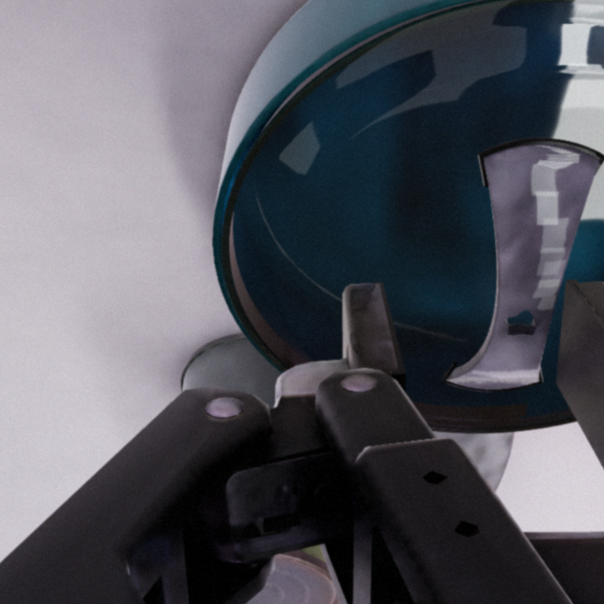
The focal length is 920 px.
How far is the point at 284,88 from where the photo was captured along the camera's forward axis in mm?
151

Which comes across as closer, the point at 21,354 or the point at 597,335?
the point at 597,335

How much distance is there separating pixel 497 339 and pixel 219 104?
0.240 ft

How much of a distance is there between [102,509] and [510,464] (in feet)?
0.660

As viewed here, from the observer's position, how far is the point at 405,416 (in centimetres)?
11.7

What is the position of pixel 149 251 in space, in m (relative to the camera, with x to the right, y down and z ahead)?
(-0.036, -0.012, 0.218)

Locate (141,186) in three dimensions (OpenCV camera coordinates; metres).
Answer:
(-0.036, -0.026, 0.204)

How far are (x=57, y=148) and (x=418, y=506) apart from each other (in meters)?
0.133

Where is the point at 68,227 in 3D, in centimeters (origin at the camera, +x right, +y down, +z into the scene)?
(-5.4, -1.7, 21.3)

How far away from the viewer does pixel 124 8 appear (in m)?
0.173

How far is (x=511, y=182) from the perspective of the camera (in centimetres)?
15.4

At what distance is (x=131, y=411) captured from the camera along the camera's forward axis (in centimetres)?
26.4

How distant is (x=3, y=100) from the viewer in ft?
0.617

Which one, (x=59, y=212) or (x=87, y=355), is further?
(x=87, y=355)

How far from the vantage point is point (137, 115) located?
0.624ft

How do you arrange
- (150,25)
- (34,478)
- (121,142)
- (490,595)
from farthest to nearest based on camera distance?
(34,478), (121,142), (150,25), (490,595)

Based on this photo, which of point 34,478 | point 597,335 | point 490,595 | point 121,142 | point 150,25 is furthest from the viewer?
point 34,478

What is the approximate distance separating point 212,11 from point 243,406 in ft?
0.284

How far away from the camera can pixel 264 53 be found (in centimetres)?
17.1

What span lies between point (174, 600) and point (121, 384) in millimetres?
153

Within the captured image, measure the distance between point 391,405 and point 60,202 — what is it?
0.115m

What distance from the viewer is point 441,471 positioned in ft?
0.323

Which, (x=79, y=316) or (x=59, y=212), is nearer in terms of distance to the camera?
(x=59, y=212)
